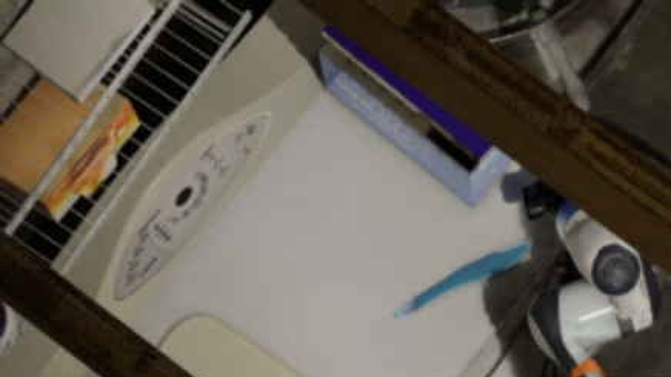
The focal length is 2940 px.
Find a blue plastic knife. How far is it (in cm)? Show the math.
Pixel: (500, 262)
Edge pixels: (394, 313), (529, 245)
Size in pixels = sqrt((529 - 394)^2 + (313 - 245)^2) = 151 px
Actual size: about 22.1 cm
Depth = focal length * actual size / size in pixels = 2940 * 22.1 / 151 = 430.3 cm
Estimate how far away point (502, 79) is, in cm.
267.0
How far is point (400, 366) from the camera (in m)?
4.281
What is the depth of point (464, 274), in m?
4.303
